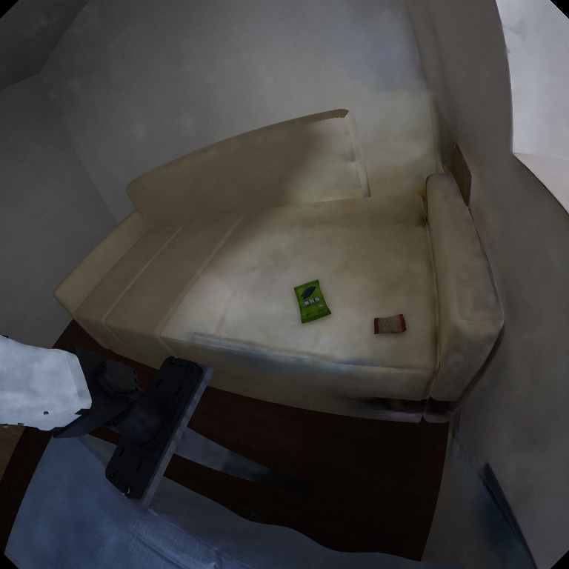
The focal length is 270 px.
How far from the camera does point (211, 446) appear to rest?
0.35m

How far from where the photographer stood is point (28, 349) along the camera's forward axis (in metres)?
0.13

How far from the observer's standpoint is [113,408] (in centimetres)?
18.3

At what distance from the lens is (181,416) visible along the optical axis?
0.28 m

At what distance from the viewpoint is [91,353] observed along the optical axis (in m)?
0.20

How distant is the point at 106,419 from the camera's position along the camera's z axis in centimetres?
18.6

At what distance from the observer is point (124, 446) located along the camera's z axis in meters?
0.25

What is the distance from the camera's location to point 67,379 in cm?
14.7

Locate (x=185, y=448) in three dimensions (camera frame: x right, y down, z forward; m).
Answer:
(-0.134, 0.222, 0.300)

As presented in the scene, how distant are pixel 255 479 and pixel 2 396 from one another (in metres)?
0.51

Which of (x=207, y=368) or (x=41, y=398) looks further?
(x=207, y=368)

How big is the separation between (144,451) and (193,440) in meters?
0.08

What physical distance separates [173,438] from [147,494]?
0.08 meters

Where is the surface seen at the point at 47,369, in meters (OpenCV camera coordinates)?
(-0.172, 0.061, 0.134)

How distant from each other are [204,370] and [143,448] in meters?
0.13

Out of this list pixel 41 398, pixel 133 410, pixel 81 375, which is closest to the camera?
pixel 41 398

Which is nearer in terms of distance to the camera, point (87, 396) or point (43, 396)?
point (43, 396)
